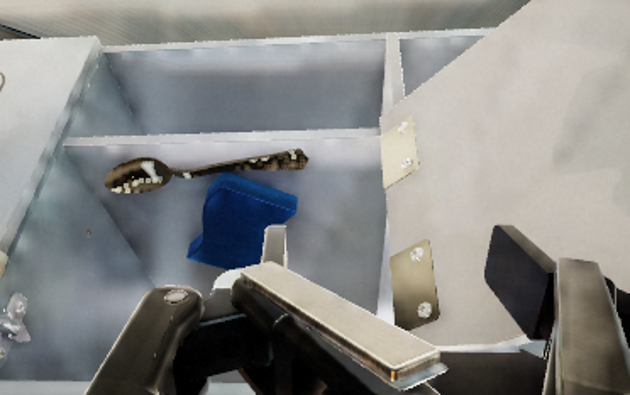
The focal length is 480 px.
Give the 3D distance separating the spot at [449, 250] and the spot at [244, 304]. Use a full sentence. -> The Euclidean distance from the spot at [449, 250] to the spot at [244, 304] measures 147 millimetres.
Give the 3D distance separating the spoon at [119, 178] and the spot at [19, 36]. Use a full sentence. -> The Euclidean distance from the spoon at [119, 178] to the spot at [19, 36] measures 248 millimetres.
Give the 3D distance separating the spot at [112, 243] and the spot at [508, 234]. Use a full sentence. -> The Euclidean distance from the spot at [112, 243] to the spot at [508, 234] measures 356 millimetres.
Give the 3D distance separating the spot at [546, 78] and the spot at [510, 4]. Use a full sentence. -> The Euclidean distance from the spot at [546, 78] to the spot at [510, 4] measures 260 millimetres.
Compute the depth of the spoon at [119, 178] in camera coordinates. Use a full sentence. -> The spoon at [119, 178] lies at roughly 363 millimetres from the camera.
